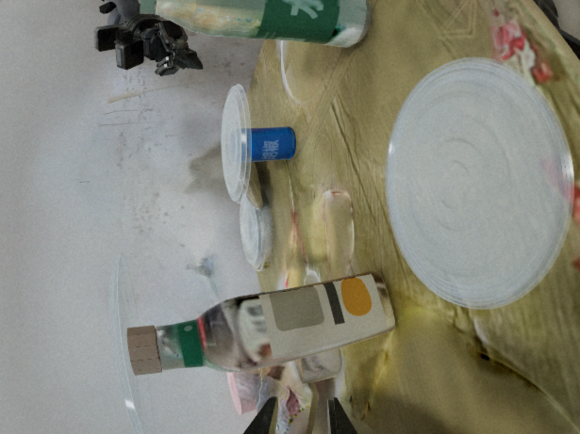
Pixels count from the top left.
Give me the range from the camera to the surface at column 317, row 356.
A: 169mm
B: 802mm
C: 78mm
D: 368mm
D
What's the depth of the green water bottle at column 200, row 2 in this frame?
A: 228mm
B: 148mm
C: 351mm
A
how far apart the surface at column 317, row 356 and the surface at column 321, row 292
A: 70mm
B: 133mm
B
